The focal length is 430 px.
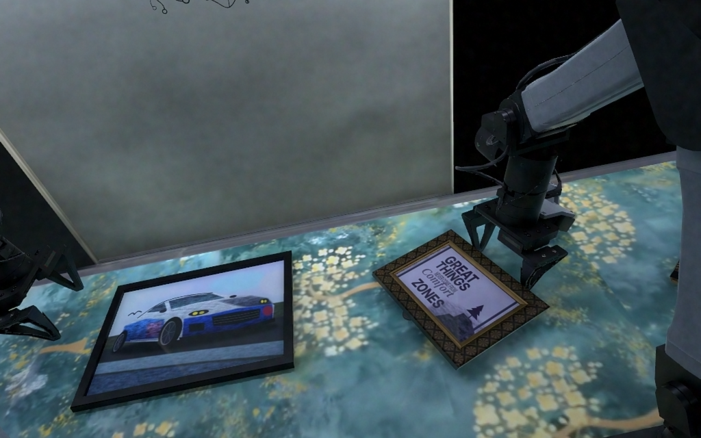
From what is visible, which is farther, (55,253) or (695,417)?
(55,253)

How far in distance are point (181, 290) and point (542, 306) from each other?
0.576 m

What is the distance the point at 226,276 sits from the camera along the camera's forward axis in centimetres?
76.1

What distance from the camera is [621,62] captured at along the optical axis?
0.350 m

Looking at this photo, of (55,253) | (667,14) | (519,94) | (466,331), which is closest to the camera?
(667,14)

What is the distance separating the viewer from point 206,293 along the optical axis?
0.737 metres

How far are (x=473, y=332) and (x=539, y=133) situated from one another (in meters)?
0.271

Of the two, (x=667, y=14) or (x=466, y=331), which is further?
(x=466, y=331)

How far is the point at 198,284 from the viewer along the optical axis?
2.485 feet

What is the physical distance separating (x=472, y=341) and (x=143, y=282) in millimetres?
566

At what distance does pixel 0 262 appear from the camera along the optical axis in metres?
0.574

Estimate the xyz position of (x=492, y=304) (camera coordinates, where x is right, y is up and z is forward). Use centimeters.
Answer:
(20.1, -12.0, 61.5)

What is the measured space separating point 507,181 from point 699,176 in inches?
10.94

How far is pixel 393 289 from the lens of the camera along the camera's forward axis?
657 mm

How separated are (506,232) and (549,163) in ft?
0.359

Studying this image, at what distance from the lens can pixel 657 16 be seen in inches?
11.29

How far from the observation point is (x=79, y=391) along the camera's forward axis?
622 mm

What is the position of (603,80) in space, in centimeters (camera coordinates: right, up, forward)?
(22.0, 12.1, 37.9)

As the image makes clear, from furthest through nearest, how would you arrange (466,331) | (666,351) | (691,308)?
(466,331), (666,351), (691,308)

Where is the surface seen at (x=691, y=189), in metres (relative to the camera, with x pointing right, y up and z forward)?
(0.250, 0.021, 0.319)

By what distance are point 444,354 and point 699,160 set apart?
364 mm

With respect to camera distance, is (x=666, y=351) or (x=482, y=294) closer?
(x=666, y=351)

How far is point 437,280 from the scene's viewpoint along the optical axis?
0.665m
